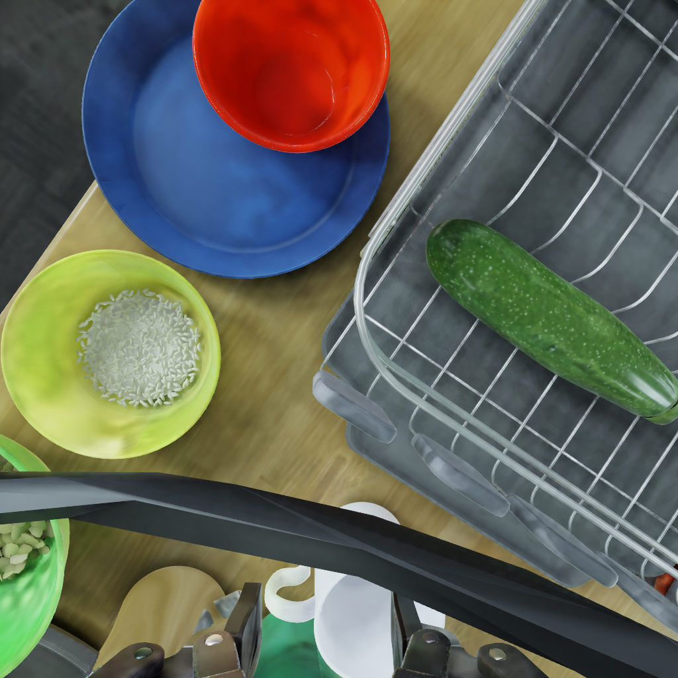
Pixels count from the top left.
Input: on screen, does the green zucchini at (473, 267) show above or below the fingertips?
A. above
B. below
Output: A. above
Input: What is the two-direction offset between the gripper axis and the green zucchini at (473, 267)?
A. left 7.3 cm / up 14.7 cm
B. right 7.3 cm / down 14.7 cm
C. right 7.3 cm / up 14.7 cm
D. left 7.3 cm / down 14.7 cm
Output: C. right 7.3 cm / up 14.7 cm
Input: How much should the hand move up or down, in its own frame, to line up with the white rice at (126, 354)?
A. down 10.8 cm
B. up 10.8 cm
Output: B. up 10.8 cm
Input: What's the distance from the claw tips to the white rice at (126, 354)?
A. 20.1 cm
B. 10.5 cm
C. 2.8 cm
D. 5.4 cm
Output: A. 20.1 cm
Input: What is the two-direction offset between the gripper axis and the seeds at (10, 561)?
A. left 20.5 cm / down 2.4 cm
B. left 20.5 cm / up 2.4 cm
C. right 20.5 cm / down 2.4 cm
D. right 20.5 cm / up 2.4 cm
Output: A. left 20.5 cm / down 2.4 cm
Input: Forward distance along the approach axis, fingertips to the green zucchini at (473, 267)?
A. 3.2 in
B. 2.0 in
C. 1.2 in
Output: C. 1.2 in
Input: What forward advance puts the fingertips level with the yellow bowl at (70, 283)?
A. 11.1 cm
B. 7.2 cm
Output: B. 7.2 cm
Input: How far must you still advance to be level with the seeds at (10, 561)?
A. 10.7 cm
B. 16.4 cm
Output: A. 10.7 cm
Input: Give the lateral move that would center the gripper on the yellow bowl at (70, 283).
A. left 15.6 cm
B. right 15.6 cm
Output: A. left 15.6 cm
